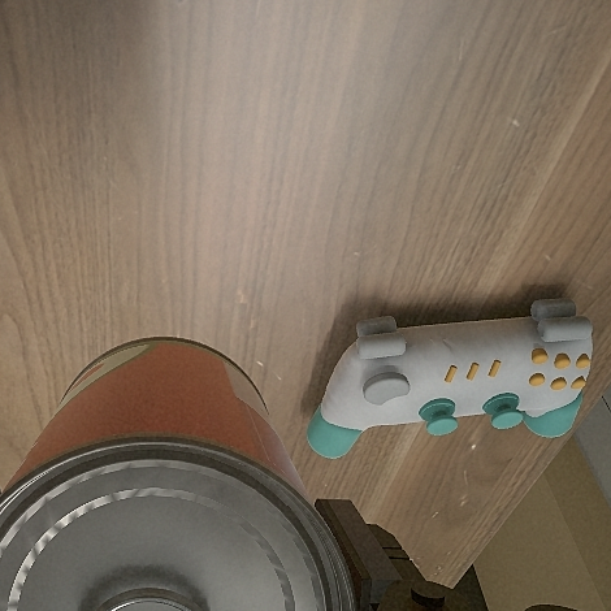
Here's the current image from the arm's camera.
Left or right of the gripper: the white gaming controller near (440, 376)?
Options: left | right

right

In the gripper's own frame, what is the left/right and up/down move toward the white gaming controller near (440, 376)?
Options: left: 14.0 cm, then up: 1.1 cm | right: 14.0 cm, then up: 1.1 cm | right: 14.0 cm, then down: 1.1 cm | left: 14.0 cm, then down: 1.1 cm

right: 14.0 cm, then down: 1.1 cm

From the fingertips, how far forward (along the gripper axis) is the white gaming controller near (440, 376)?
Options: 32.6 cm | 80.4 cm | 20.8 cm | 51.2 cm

20.8 cm

